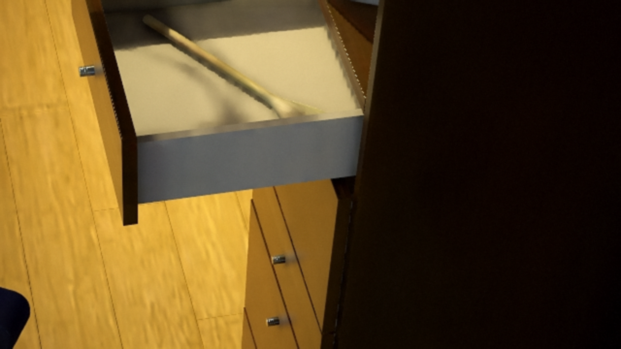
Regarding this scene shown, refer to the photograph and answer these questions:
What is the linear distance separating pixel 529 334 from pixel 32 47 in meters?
1.664

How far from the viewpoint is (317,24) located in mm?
1885

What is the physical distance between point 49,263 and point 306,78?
1.215 metres

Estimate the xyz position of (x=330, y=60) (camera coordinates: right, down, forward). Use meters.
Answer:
(0.023, -0.131, 1.842)

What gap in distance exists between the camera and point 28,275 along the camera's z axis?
2.881 meters

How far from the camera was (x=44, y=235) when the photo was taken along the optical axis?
2.954m

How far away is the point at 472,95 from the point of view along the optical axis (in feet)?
5.376

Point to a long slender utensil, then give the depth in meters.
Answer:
[292, 108], 1.760 meters

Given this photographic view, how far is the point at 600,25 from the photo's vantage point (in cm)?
161.4

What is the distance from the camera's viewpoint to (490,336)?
194.8cm

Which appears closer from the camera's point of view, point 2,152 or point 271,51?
point 271,51

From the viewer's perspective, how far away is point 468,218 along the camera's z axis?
1.777 m

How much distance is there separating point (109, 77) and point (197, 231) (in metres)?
1.365

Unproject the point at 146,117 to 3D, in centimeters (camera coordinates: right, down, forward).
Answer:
(-18.0, -6.2, 175.2)

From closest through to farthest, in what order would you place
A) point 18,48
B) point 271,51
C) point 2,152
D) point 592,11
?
point 592,11, point 271,51, point 2,152, point 18,48

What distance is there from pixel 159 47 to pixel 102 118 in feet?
0.508

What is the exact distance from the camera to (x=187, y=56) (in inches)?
71.99

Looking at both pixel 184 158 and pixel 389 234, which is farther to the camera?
pixel 389 234
